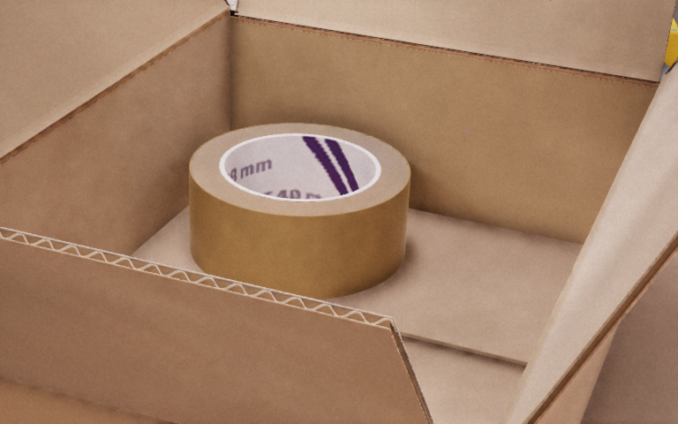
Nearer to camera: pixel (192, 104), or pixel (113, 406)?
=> pixel (113, 406)
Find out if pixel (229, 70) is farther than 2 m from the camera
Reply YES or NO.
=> NO
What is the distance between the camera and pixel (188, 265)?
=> roughly 0.652 m
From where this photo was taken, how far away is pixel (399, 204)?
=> roughly 0.636 m
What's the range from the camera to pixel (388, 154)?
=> roughly 0.674 m
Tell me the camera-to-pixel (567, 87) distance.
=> roughly 0.658 m
